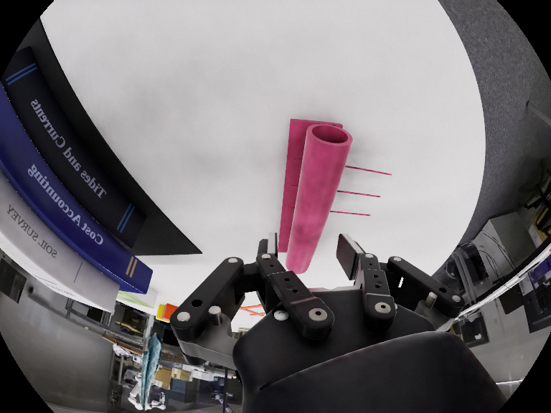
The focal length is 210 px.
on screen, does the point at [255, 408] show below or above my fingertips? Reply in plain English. In the image, the point at [255, 408] is below the fingertips.
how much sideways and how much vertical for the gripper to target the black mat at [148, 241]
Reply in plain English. Slide 8 inches left and 2 inches down.
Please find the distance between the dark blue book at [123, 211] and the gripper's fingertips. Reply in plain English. About 7 inches.
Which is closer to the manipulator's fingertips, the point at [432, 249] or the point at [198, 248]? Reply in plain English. Should be the point at [198, 248].
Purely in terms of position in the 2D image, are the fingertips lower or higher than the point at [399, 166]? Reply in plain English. The fingertips are lower in the 2D image.
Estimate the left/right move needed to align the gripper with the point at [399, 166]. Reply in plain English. I'd say 3 inches right.
